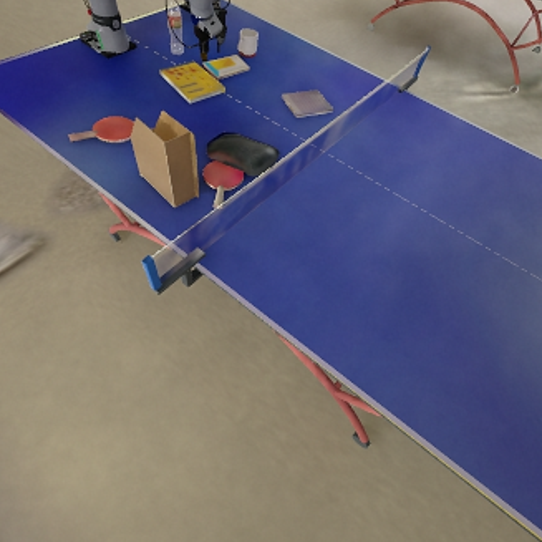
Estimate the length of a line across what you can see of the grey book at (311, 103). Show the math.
Actual span ≈ 19.8 cm
Edges: (288, 106), (328, 101)
Apparent span = √((328 − 288)² + (106 − 101)²) = 40 px
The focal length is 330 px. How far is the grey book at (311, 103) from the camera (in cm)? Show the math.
Depth = focal length × actual span ÷ apparent span = 330 × 19.8 ÷ 40 = 163.3 cm
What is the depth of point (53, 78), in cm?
145.1
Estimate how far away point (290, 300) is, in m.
1.014
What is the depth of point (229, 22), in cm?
190.9
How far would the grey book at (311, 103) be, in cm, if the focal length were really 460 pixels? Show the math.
Depth = focal length × actual span ÷ apparent span = 460 × 19.8 ÷ 40 = 227.7 cm
